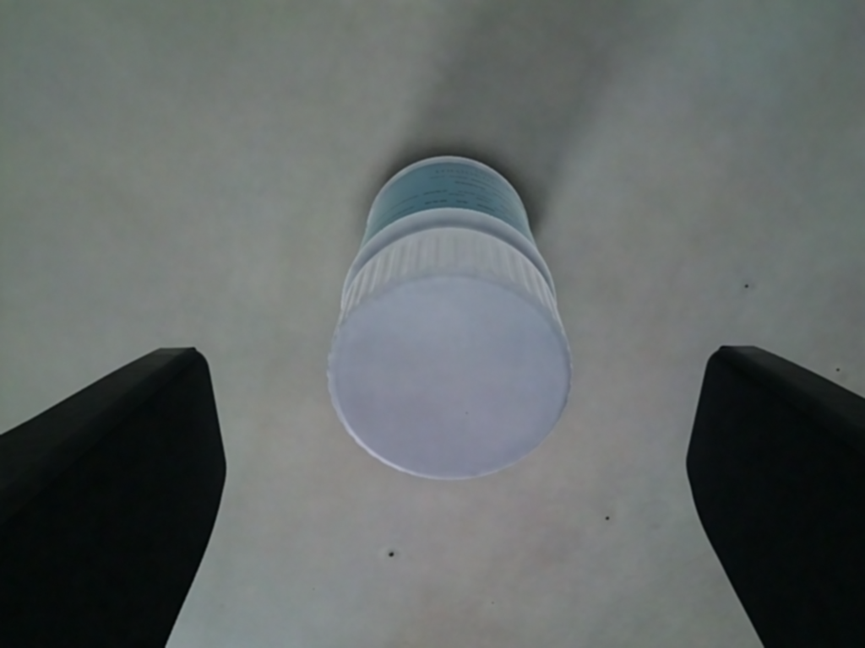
Vertical offset of point [499, 3] w.r.t. gripper axis, gripper frame. No need to be exact. Say it as you would aloud.
Answer:
Five centimetres up
From the jaws, how far left or right is point [183, 129]? No need to be exact. Say it as you would aloud.
Answer:
Six centimetres left
Along the hand's own axes, what displacement gets it to point [356, 8]? No need to be exact. Say it as you would aloud.
Answer:
Two centimetres left, five centimetres up and eight centimetres forward
